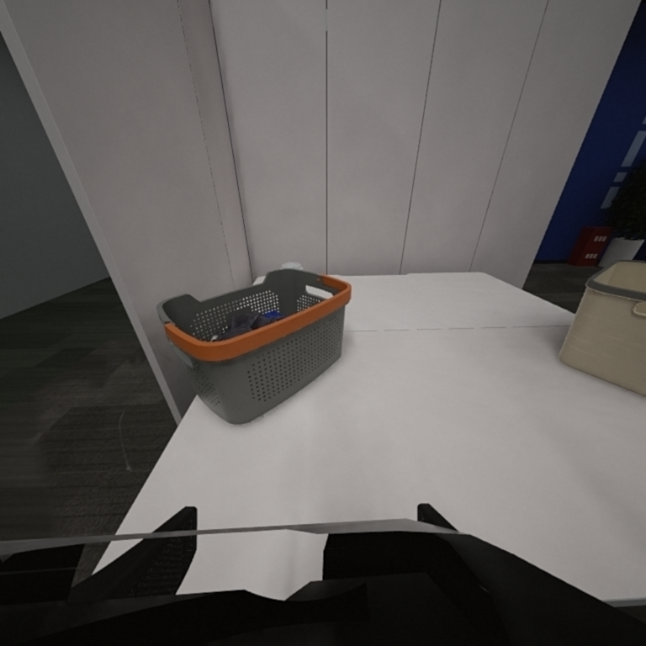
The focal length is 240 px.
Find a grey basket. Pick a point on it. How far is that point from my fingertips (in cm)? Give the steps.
Where the fingertips would meet: pixel (307, 521), depth: about 10.9 cm
Grey basket: pixel (219, 364), depth: about 36.7 cm
Forward = object depth - fingertip depth = 36.7 - 10.9 = 25.8 cm
Right of the fingertips: about -15.4 cm
Down from the fingertips: about -2.7 cm
Straight-line distance = sqrt(forward^2 + right^2 + down^2) = sqrt(25.8^2 + (-15.4)^2 + (-2.7)^2) = 30.2 cm
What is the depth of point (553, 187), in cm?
123.1
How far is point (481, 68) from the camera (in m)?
0.967
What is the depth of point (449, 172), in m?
1.136
